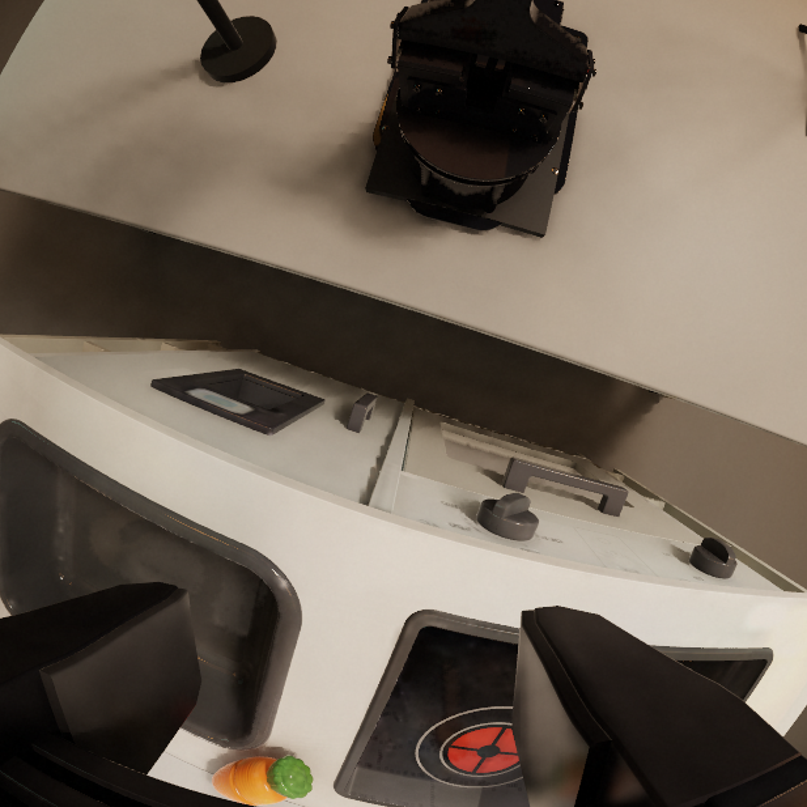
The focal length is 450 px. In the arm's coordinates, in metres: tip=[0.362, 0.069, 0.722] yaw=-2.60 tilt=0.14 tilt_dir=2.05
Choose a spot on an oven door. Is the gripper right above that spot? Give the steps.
Oven door: at (474, 467)
Where the gripper would land: (417, 377)
Error right in the picture ≈ 0.060 m
Error up in the picture ≈ -0.063 m
Picture right, in the arm's axes = (cos(yaw), sin(yaw)) = (cos(-2.60), sin(-2.60)) = (-0.857, -0.516)
Picture up, in the arm's axes = (-sin(yaw), cos(yaw)) = (0.516, -0.857)
Move = error right × picture right + error up × picture up = 0.060 × (-0.857, -0.516) + (-0.063) × (0.516, -0.857) = (-0.084, 0.023) m
Goal = tip + move = (0.362, 0.069) + (-0.084, 0.023) = (0.278, 0.092) m
Distance to move = √((-0.084)² + 0.023²) = 0.087 m
Lined up (within 0.02 m)? 0.087 ≥ 0.02, so no
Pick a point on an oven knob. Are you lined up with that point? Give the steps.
Oven knob: at (510, 521)
Where the gripper would land: (417, 377)
Error right in the picture ≈ 0.064 m
Error up in the picture ≈ -0.051 m
Picture right, in the arm's axes = (cos(yaw), sin(yaw)) = (cos(-2.60), sin(-2.60)) = (-0.857, -0.516)
Picture up, in the arm's axes = (-sin(yaw), cos(yaw)) = (0.516, -0.857)
Move = error right × picture right + error up × picture up = 0.064 × (-0.857, -0.516) + (-0.051) × (0.516, -0.857) = (-0.081, 0.011) m
Goal = tip + move = (0.362, 0.069) + (-0.081, 0.011) = (0.281, 0.080) m
Distance to move = √((-0.081)² + 0.011²) = 0.082 m
Lined up (within 0.02 m)? 0.082 ≥ 0.02, so no
